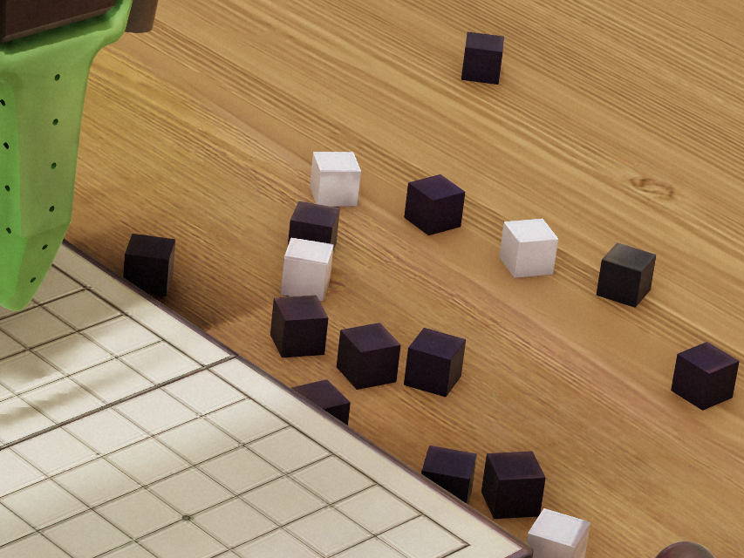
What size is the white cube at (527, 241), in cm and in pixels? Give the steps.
Physical span ≈ 1.5 cm
Endpoints: (526, 219), (530, 276)
Apparent span = sqrt((530 - 526)^2 + (276 - 219)^2) = 57 px
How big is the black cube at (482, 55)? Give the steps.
Physical span ≈ 1.5 cm
Endpoints: (479, 82), (486, 34)
Apparent span = sqrt((486 - 479)^2 + (82 - 34)^2) = 49 px
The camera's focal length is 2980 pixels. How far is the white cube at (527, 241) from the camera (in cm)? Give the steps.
Depth = focal length * physical span / apparent span = 2980 * 1.5 / 57 = 78.4 cm
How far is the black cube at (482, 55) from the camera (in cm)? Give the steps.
Depth = focal length * physical span / apparent span = 2980 * 1.5 / 49 = 91.2 cm
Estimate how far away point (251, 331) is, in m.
0.716
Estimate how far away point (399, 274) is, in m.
0.748
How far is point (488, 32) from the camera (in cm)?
87.9
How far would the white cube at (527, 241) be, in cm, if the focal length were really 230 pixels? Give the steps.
Depth = focal length * physical span / apparent span = 230 * 1.5 / 57 = 6.1 cm
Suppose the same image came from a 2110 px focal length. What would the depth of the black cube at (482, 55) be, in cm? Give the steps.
Depth = focal length * physical span / apparent span = 2110 * 1.5 / 49 = 64.6 cm
